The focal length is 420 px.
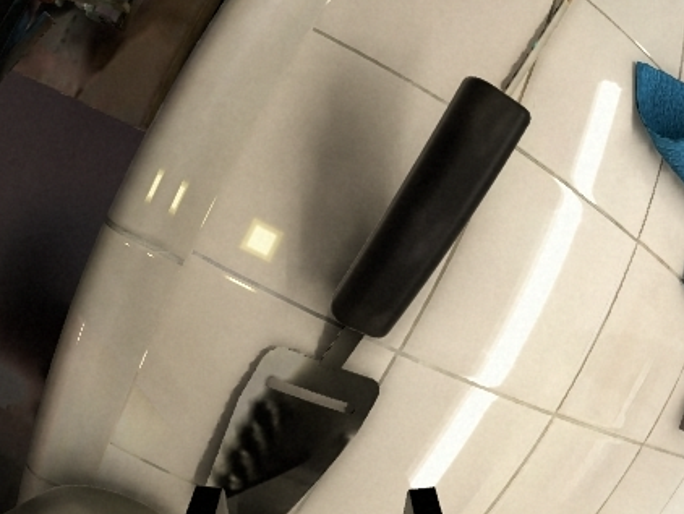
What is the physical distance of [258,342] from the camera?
0.179 meters

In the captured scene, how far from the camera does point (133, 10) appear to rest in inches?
10.38

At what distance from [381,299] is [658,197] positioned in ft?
0.633

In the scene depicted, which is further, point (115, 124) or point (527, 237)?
point (115, 124)

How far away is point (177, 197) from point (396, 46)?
0.385ft

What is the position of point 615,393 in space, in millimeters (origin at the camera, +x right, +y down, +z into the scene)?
(172, 90, 218)

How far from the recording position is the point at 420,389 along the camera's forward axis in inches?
7.63

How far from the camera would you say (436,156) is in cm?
13.3

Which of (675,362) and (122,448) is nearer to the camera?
(122,448)

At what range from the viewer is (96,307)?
16.3cm

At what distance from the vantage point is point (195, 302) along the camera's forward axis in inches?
6.79

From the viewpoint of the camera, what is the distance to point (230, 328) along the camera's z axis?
176 mm

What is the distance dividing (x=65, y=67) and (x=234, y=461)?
1.062 feet

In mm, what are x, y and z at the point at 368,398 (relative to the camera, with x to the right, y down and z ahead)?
(13, 65, 187)

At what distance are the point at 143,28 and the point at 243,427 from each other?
303 millimetres

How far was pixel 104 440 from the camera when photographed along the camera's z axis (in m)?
0.175

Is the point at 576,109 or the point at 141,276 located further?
the point at 576,109
